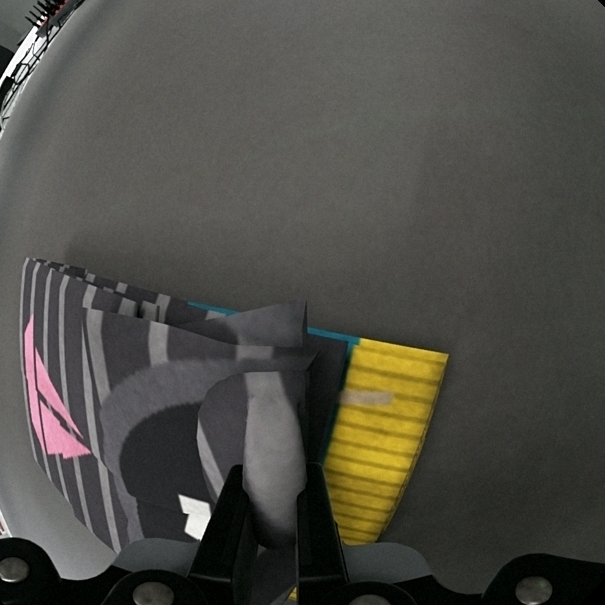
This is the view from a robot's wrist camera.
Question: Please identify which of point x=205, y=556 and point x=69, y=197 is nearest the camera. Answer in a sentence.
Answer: Point x=205, y=556 sits closer.

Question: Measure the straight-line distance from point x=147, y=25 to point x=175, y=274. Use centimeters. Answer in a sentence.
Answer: My estimate is 24.3 centimetres.

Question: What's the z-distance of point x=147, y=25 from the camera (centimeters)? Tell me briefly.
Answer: Somewhere near 14.7 centimetres.

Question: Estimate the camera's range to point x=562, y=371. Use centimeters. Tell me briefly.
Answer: Close to 8.9 centimetres.

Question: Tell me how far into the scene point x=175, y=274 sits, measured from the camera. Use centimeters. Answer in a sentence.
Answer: Point x=175, y=274 sits about 13.2 centimetres away.

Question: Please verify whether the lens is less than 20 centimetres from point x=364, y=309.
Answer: Yep

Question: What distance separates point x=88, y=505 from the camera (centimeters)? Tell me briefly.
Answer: 10.3 centimetres from the camera.

